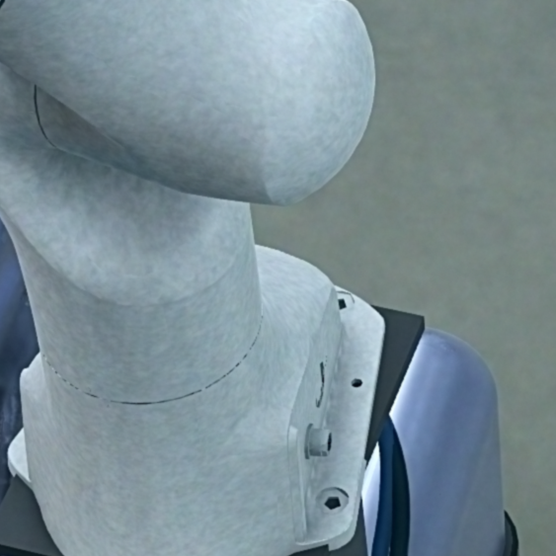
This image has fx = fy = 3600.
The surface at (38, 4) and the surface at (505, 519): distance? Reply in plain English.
1.14 m or so.
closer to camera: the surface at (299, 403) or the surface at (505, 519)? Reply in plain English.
That would be the surface at (299, 403).
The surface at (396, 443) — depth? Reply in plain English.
2.03 m.
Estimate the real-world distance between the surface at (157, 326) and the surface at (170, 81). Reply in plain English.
Just about 0.19 m.
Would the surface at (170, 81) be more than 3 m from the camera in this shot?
No.
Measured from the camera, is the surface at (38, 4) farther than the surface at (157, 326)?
No.
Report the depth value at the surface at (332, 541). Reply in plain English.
About 1.81 m.
